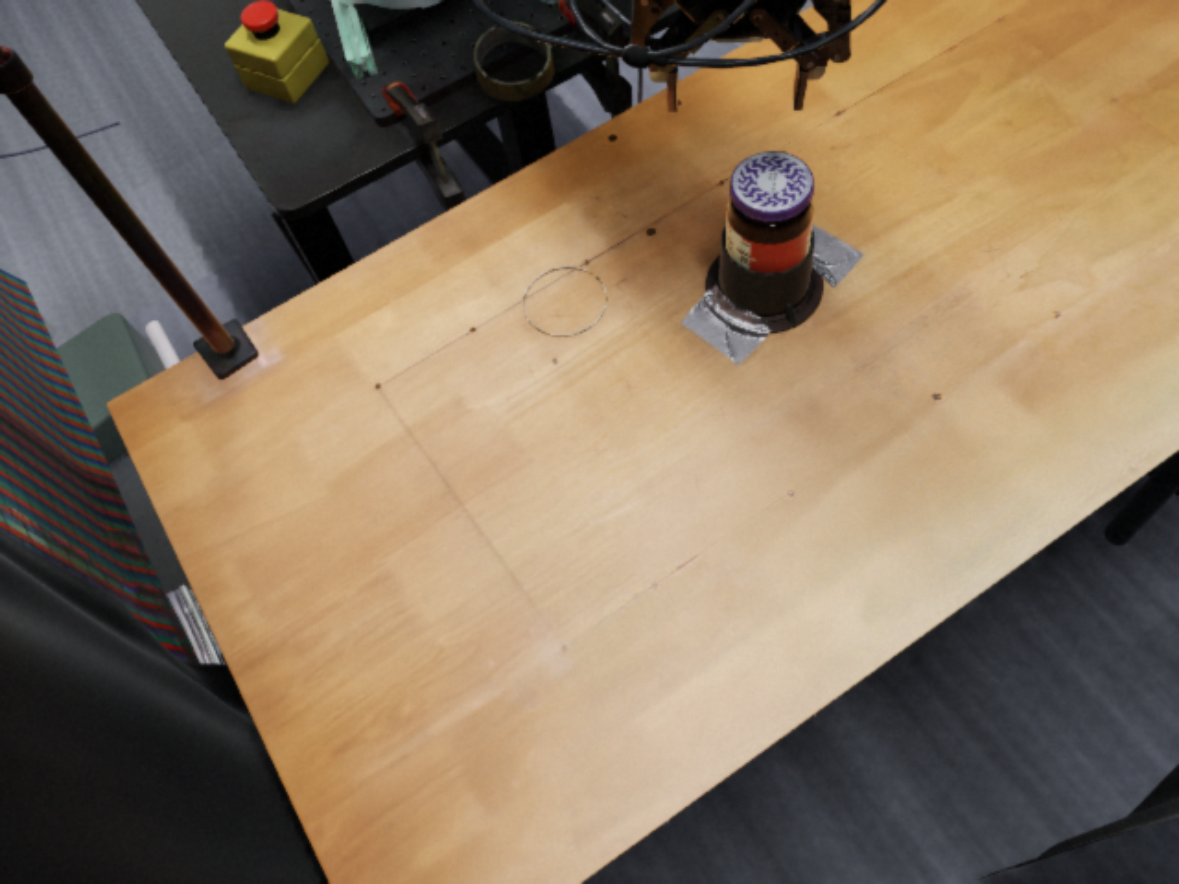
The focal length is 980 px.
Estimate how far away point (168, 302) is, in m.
2.102
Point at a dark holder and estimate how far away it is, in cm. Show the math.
Position in the image: (780, 293)
Endpoints: (705, 278), (823, 283)
Span in the image = √((823 - 705)² + (283 - 278)²) = 118 px
Real span ≈ 10.6 cm
Distance from the camera = focal length · real span / span in the image = 980 · 10.6 / 118 = 88.0 cm
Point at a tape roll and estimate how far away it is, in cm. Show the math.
Position in the image: (496, 87)
Endpoints: (473, 53), (550, 82)
Span in the image = √((550 - 473)² + (82 - 53)²) = 82 px
Real span ≈ 8.9 cm
Distance from the camera = focal length · real span / span in the image = 980 · 8.9 / 82 = 106.4 cm
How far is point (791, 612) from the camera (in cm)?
75.6
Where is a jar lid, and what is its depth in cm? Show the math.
Position in the image: (776, 172)
Endpoints: (729, 186), (813, 186)
Span in the image = 813 - 729 = 84 px
Real span ≈ 6.6 cm
Distance from the camera = focal length · real span / span in the image = 980 · 6.6 / 84 = 77.0 cm
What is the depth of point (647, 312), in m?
0.903
